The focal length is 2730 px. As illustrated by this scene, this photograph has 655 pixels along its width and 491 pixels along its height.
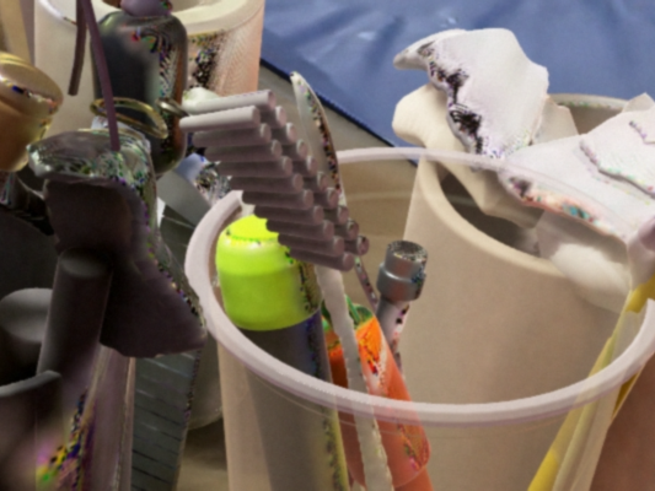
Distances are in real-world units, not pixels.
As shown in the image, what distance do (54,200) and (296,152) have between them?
0.050 meters

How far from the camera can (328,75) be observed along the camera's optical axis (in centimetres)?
79.9

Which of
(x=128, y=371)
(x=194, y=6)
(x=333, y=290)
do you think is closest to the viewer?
(x=333, y=290)

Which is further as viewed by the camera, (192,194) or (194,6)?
(194,6)

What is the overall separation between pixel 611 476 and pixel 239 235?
12.8 cm

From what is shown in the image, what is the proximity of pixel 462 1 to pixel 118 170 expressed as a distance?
0.375 metres

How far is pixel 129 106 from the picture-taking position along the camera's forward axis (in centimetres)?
48.8

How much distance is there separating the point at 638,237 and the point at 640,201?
0.092m

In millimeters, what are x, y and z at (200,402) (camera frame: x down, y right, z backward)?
(37, -30, -647)

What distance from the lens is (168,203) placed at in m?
0.574

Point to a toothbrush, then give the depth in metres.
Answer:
(268, 182), 0.475 metres

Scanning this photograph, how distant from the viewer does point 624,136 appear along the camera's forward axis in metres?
0.585

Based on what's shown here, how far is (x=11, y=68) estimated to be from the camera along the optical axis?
479mm

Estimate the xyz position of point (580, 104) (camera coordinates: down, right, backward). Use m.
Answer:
(-0.033, 0.059, -0.641)

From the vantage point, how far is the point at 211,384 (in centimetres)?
64.4

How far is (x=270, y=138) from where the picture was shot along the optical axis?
1.545ft

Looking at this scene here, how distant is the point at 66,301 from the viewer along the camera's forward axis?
0.488 metres

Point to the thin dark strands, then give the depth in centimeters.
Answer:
(86, 15), 45.6 centimeters

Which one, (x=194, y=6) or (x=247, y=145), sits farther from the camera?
(x=194, y=6)
